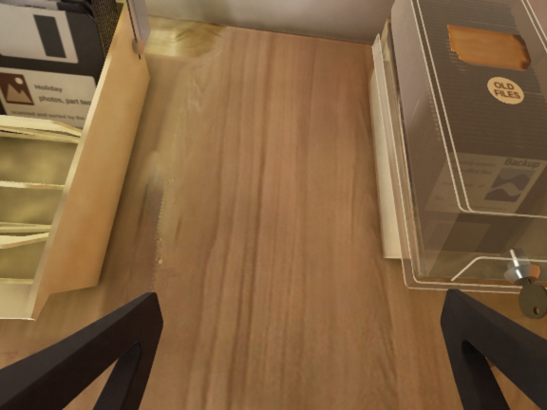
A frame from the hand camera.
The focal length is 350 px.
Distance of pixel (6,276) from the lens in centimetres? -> About 25.5 cm from the camera.
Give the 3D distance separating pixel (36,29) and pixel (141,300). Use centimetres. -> They're about 23.9 cm apart.
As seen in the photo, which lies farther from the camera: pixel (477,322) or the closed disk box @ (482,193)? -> I think the closed disk box @ (482,193).
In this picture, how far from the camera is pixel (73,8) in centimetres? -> Roughly 24.6 cm from the viewpoint.
